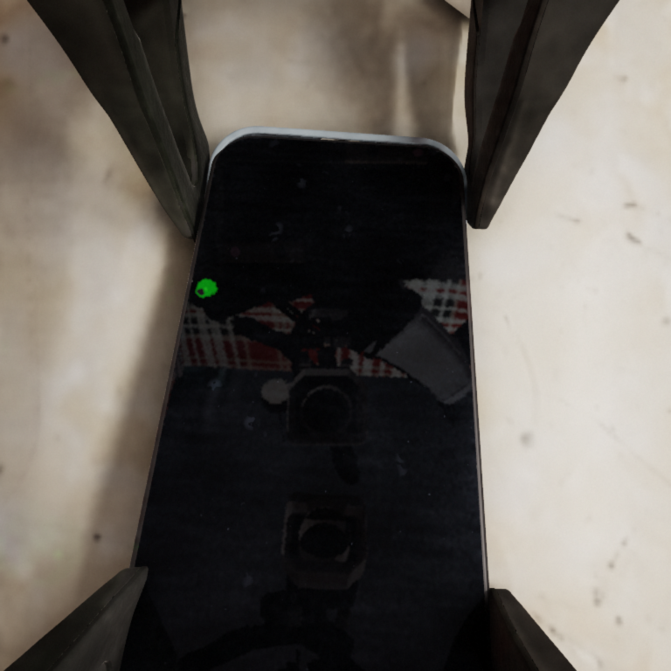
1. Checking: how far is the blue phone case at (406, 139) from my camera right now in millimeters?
137 millimeters.
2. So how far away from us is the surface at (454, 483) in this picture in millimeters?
100 millimeters.
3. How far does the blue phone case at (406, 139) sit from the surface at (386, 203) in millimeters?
23 millimeters.
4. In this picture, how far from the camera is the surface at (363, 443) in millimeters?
103 millimeters.
